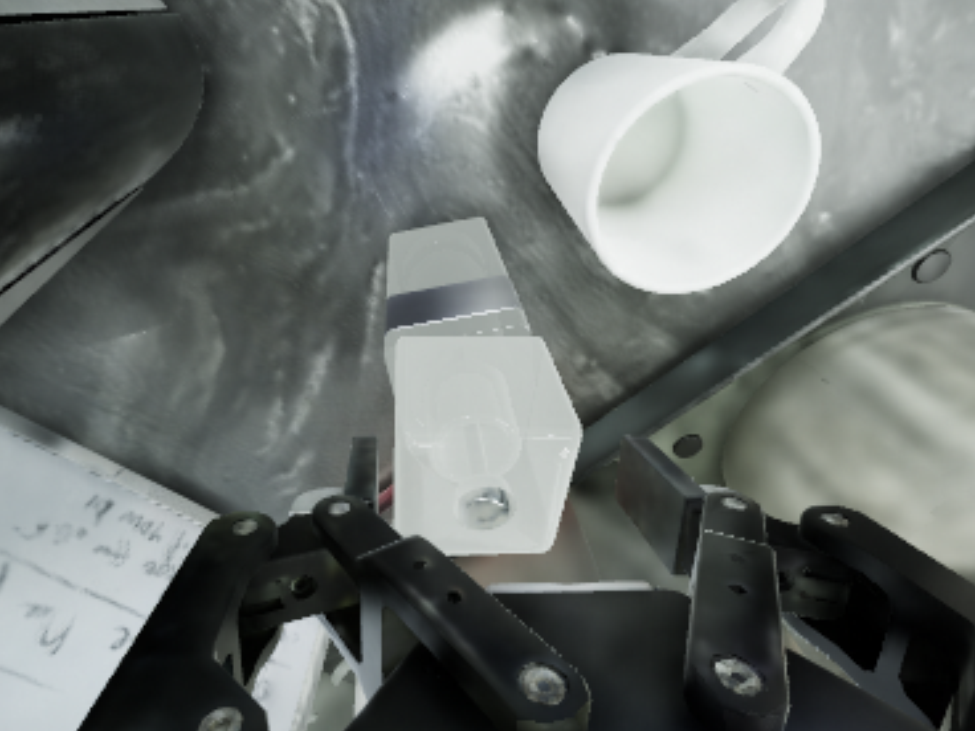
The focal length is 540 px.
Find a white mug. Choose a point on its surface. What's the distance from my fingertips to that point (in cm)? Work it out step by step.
Where the fingertips would meet: at (495, 455), depth: about 17.1 cm
White mug: at (695, 123), depth: about 22.1 cm
Forward = object depth - fingertip depth = 22.1 - 17.1 = 5.0 cm
Right of the fingertips: about 8.9 cm
Down from the fingertips: about -12.6 cm
Total distance = sqrt(forward^2 + right^2 + down^2) = sqrt(5.0^2 + 8.9^2 + (-12.6)^2) = 16.2 cm
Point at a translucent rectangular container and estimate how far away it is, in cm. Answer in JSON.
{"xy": [472, 284], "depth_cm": 19.5}
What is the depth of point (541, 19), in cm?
21.2
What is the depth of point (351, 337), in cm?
28.7
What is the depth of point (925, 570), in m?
0.098
